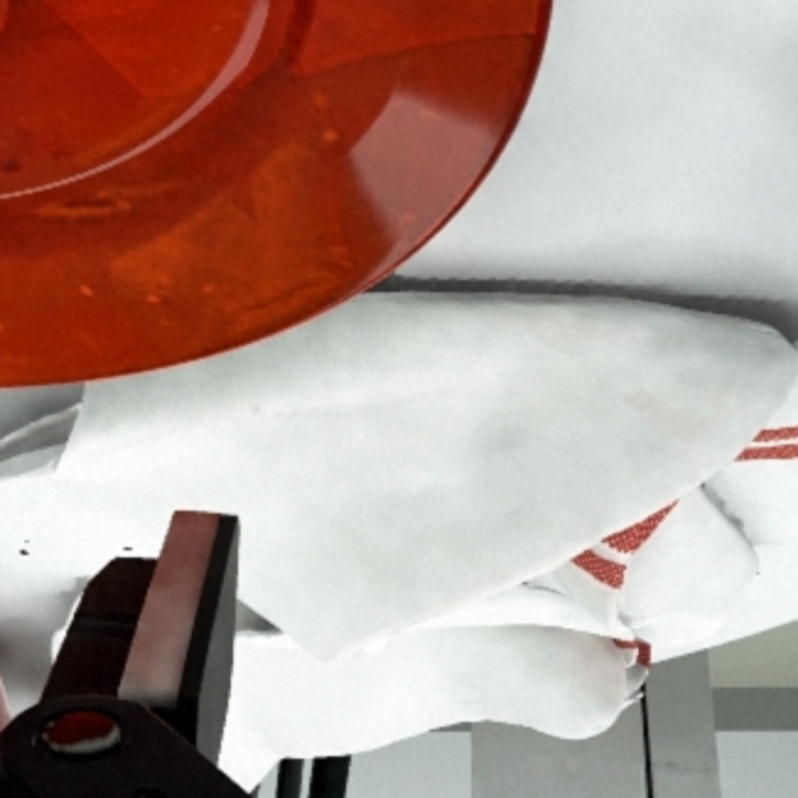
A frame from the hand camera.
need to line the fingers up with point (443, 531), which way, left or right? Tell me briefly.
Answer:
Left!
Is the gripper more to the left than point (421, 438) is? Answer yes or no.
Answer:
no
sideways move needed to align with point (376, 526) in centimeters? Tell me briefly.
Answer:
Roughly 3.1 centimeters to the left for point (376, 526).
what's the forward distance to point (376, 526) from the fingertips along the tool axis
Give it in centimeters. Tell me briefly.
Answer:
Point (376, 526) is 21.8 centimeters ahead.
